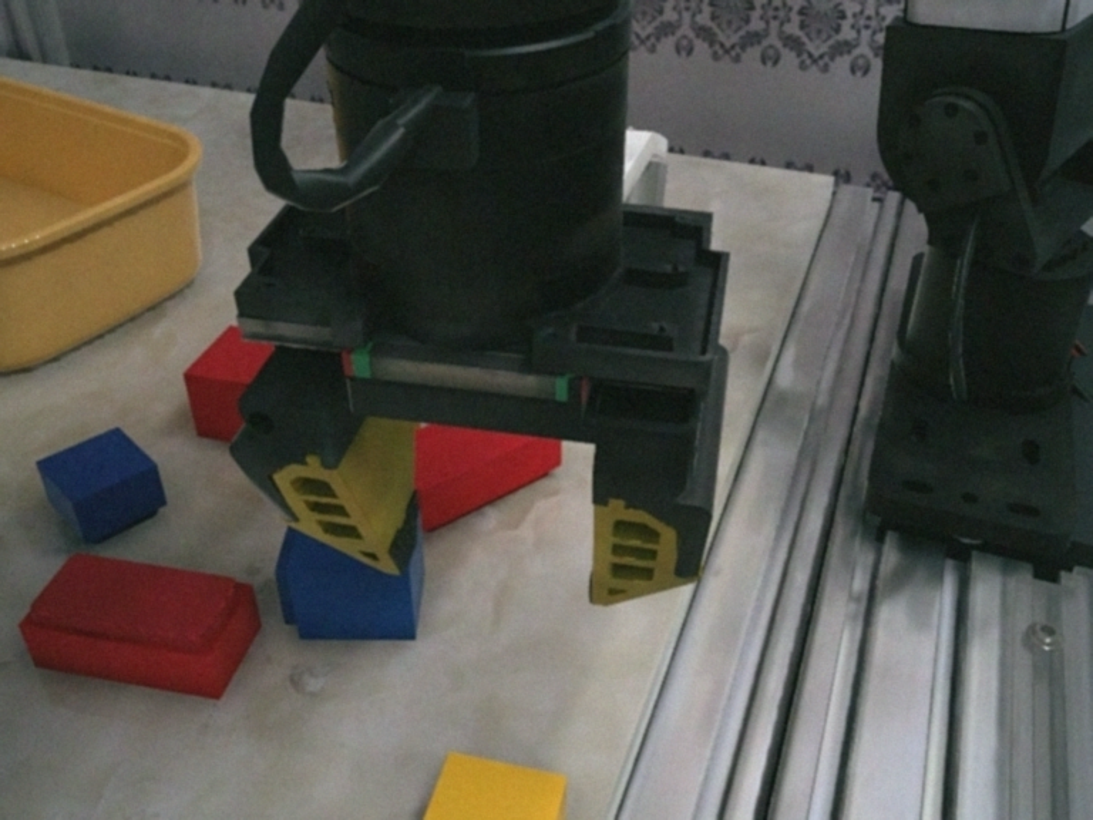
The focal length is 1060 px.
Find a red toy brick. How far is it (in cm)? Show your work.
Location: (199, 656)
Edge pixels: (31, 604), (251, 643)
Apparent span = sqrt((251 - 31)^2 + (643 - 604)^2) = 223 px
Real span: about 6.7 cm
Distance from the camera = focal length * real span / apparent span = 1060 * 6.7 / 223 = 31.8 cm
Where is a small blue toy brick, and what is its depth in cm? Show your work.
Location: (93, 503)
Edge pixels: (54, 508), (157, 464)
Apparent span = sqrt((157 - 54)^2 + (508 - 464)^2) = 112 px
Real span: about 4.3 cm
Distance from the camera = focal length * real span / apparent span = 1060 * 4.3 / 112 = 40.7 cm
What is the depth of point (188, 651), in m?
0.320
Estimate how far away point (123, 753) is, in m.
0.313
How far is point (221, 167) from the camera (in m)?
0.664
